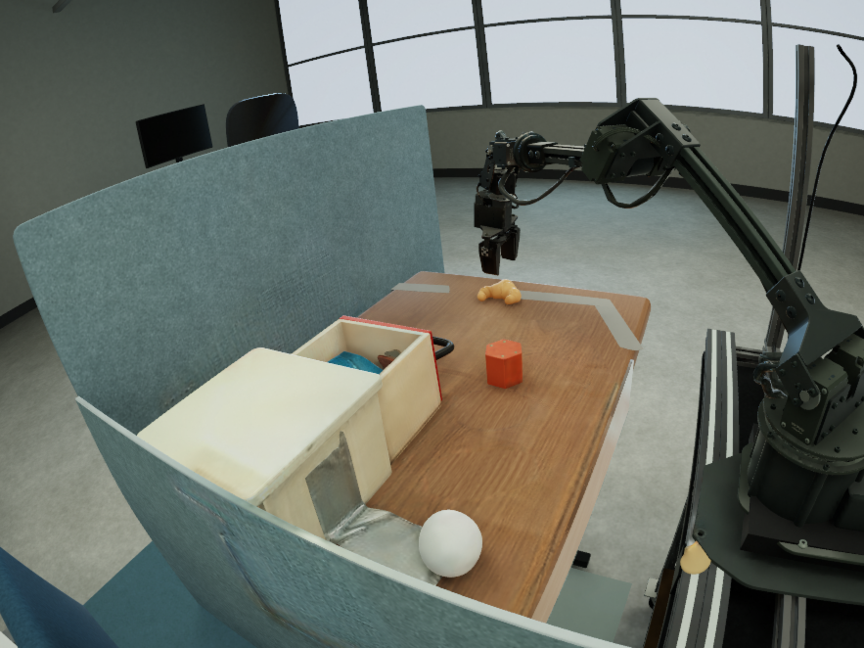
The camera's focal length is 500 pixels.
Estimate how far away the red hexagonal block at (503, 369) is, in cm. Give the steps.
Real size ≈ 5.5 cm
Endpoints: (503, 339), (503, 388)
Apparent size = 388 − 339 = 49 px
Depth = focal length × real size / apparent size = 500 × 5.5 / 49 = 56.1 cm
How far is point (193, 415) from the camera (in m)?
0.372
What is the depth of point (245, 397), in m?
0.388
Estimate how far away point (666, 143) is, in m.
0.347
